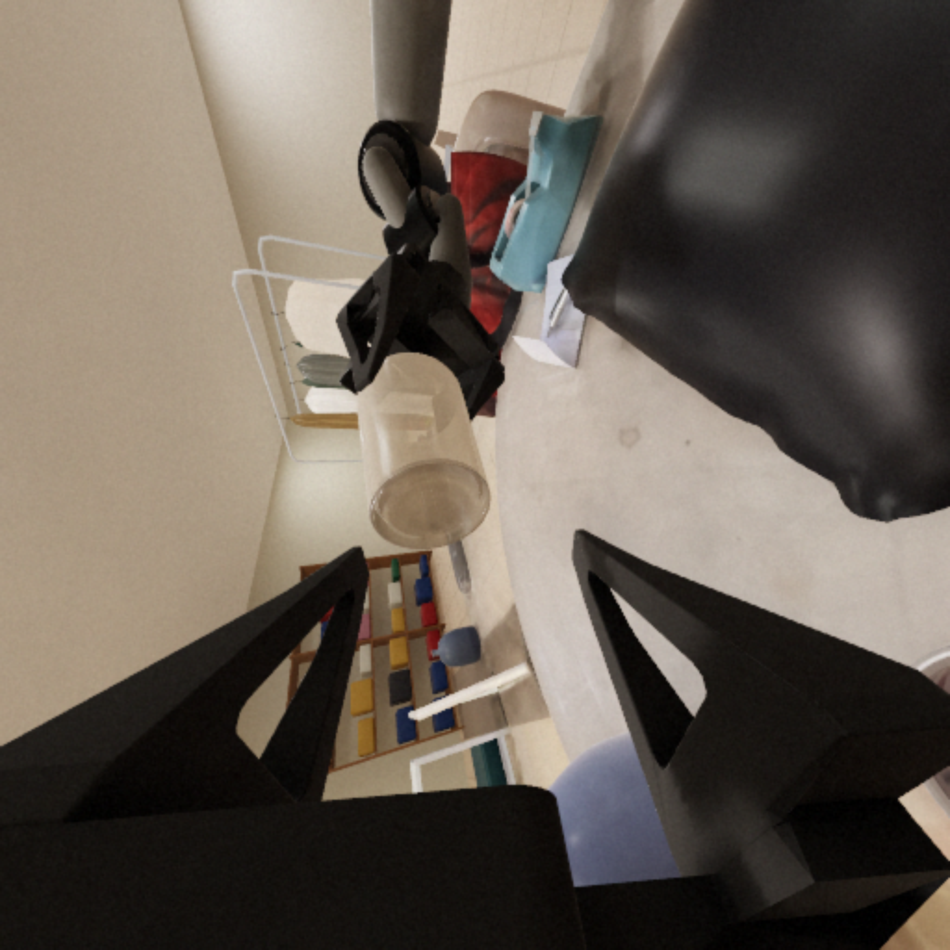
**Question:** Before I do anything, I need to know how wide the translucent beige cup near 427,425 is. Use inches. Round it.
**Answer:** 2 in.

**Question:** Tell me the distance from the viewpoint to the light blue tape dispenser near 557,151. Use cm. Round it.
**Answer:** 31 cm.

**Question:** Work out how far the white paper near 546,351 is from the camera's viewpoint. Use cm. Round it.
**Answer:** 35 cm.

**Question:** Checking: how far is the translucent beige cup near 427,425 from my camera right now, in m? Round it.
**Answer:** 0.13 m.

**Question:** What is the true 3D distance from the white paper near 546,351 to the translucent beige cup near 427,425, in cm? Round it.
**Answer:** 27 cm.

